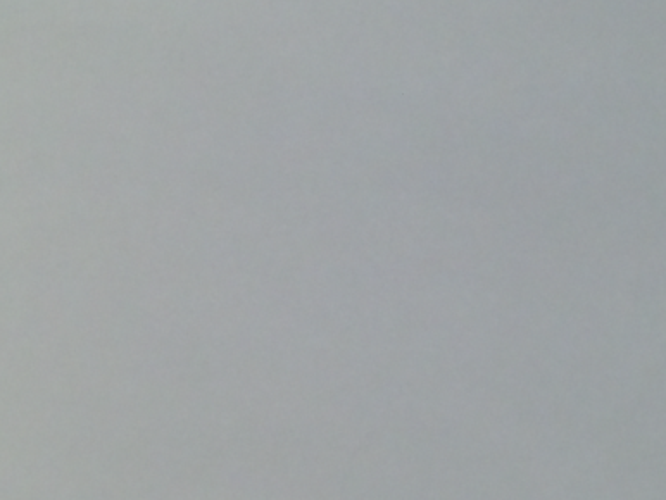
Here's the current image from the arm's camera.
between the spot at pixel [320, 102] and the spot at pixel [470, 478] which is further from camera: The spot at pixel [320, 102]
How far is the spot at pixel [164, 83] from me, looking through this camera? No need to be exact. 32 centimeters
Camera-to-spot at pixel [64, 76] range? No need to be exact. 32 centimeters
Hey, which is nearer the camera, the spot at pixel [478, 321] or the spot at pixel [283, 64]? The spot at pixel [478, 321]
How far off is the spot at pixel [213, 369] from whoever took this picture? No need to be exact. 26 centimeters
